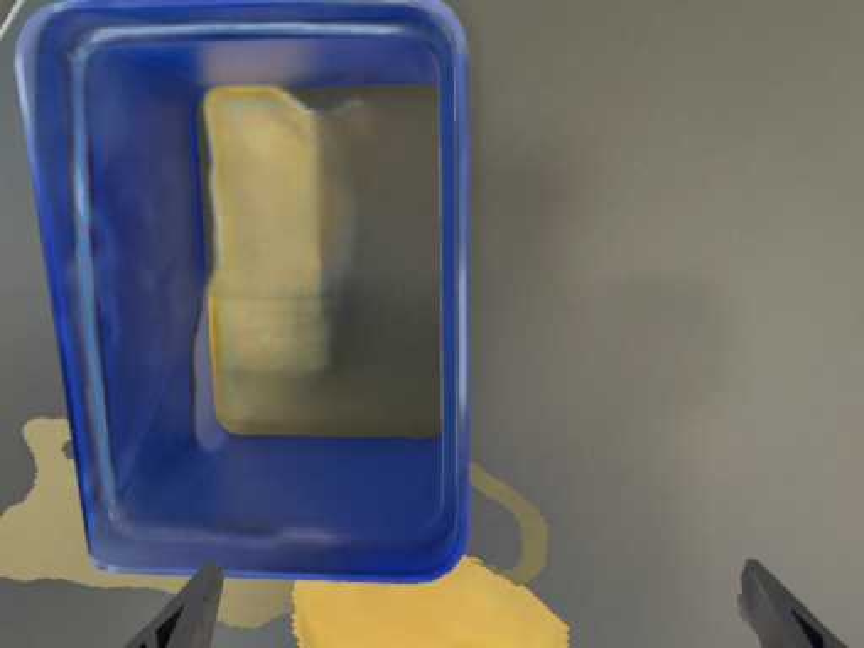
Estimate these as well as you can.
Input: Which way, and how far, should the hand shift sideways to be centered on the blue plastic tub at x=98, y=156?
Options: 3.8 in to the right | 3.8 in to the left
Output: 3.8 in to the left
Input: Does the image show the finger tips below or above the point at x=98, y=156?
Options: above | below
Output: below
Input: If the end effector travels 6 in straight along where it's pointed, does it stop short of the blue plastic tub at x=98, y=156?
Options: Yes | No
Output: No
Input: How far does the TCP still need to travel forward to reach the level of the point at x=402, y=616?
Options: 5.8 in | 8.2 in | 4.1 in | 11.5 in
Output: 4.1 in
